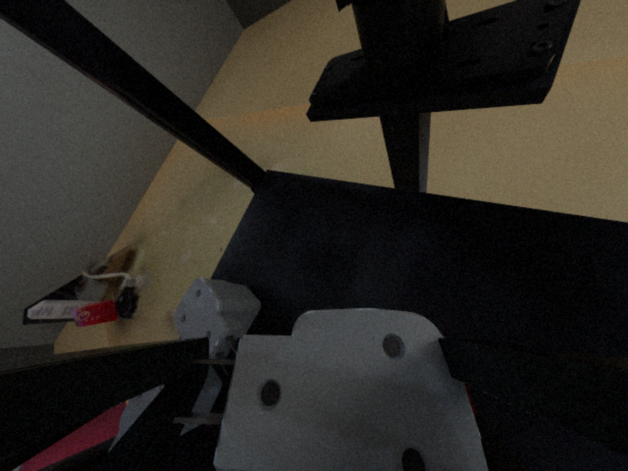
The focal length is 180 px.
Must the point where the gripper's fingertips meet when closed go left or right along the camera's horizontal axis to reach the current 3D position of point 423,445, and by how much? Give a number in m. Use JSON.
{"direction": "right", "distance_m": 0.024}

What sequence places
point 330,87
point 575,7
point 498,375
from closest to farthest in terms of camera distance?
1. point 498,375
2. point 575,7
3. point 330,87

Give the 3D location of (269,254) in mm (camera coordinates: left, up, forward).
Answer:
(46, -20, 187)

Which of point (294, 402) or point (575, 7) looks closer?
point (294, 402)

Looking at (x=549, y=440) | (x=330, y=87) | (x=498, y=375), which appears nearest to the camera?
(x=498, y=375)

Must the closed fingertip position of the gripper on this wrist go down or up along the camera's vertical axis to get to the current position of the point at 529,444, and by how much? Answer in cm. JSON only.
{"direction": "down", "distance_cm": 4.6}

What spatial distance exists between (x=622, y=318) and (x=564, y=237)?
0.038 m

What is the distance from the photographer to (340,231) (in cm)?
15.7

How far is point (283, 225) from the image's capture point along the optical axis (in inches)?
7.55

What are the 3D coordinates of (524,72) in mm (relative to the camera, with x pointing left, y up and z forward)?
(-138, 107, 120)

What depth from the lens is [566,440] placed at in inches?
2.96

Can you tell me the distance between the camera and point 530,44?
4.81 inches

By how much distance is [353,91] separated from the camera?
19.1 centimetres

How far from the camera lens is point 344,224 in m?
0.157

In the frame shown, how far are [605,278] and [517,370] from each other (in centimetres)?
11.0

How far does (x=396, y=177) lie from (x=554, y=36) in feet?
0.636

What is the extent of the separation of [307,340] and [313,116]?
256 millimetres

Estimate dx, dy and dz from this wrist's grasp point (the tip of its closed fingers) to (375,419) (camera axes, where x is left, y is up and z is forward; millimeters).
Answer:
(-14, 1, -22)

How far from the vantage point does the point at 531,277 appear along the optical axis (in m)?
0.095

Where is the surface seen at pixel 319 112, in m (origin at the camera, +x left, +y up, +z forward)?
(-0.007, 0.150, 0.223)

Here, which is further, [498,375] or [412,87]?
[412,87]

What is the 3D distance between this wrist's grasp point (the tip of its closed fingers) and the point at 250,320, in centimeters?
11.9

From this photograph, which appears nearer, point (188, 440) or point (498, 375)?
point (498, 375)

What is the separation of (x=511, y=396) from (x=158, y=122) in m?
0.246

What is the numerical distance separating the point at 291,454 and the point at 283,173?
0.220m

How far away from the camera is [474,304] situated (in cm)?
10.2

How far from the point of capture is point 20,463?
5.98 inches
